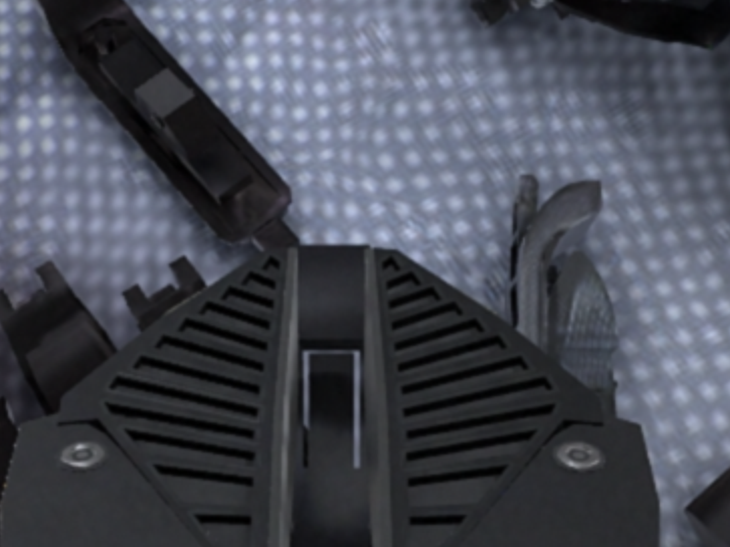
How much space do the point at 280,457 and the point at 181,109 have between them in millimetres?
128

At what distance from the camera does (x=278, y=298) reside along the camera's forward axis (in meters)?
0.181

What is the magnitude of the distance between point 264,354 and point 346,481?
32 millimetres

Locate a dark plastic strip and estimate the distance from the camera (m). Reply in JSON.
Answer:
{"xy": [574, 208], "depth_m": 0.260}

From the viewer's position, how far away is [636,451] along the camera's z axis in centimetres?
15.5

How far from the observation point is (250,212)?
10.67 inches

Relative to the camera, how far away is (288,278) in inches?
7.34

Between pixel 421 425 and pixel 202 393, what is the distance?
26mm

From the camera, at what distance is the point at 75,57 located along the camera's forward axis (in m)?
0.282

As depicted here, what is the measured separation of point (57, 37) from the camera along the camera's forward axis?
28.1 cm

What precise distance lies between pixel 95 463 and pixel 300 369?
5.7cm

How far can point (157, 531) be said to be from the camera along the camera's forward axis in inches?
5.57

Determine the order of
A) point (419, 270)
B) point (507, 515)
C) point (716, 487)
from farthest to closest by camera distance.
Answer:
point (716, 487) → point (419, 270) → point (507, 515)

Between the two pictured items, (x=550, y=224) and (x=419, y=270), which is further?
(x=550, y=224)

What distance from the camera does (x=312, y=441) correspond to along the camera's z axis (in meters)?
0.199

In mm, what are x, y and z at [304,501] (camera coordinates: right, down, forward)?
(-8, 31, 195)

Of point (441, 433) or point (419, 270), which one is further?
point (419, 270)

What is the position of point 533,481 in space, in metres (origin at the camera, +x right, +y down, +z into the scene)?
(0.018, 0.022, 0.150)
